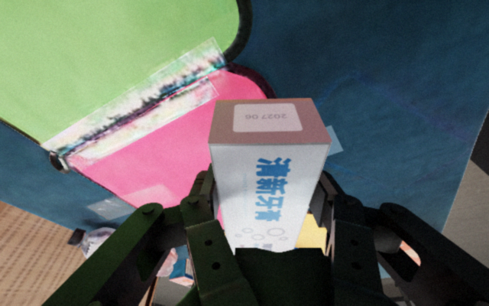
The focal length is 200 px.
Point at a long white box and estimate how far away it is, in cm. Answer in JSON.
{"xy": [271, 197], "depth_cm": 12.2}
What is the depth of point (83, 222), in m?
0.411
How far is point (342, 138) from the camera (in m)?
0.261
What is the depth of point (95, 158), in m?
0.278
